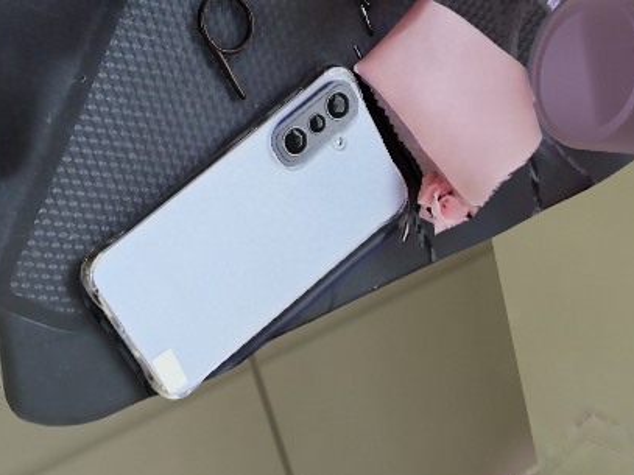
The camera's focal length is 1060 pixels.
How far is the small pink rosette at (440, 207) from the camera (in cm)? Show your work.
Physical size ≈ 2.8 cm
Opposite edges: (420, 189), (459, 224)
Size in pixels = sqrt((459 - 420)^2 + (224 - 189)^2) = 52 px
Distance = focal length * physical size / size in pixels = 1060 * 2.8 / 52 = 57.1 cm
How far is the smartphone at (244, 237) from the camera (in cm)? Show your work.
Physical size ≈ 17.0 cm
Opposite edges: (121, 336), (378, 131)
Size in pixels = sqrt((378 - 121)^2 + (336 - 131)^2) = 329 px
Distance = focal length * physical size / size in pixels = 1060 * 17.0 / 329 = 54.8 cm
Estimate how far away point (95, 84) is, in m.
0.49
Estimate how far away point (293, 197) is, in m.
0.54
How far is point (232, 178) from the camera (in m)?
0.52
